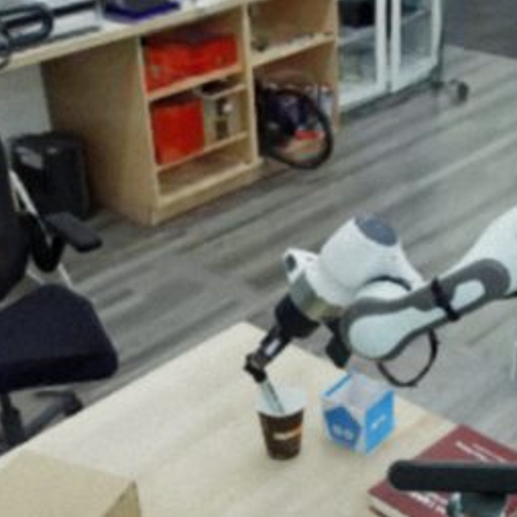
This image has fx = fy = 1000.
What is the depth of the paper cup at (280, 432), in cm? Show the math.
True span ≈ 12.7 cm
Opposite edges: (280, 385), (280, 459)
Span in pixels = 459 − 385 = 74 px
Distance from the camera = focal length × true span / span in pixels = 1000 × 12.7 / 74 = 171.6 cm
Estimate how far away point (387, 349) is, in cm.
142.1
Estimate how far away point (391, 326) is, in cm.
140.4
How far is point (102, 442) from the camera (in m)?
1.780
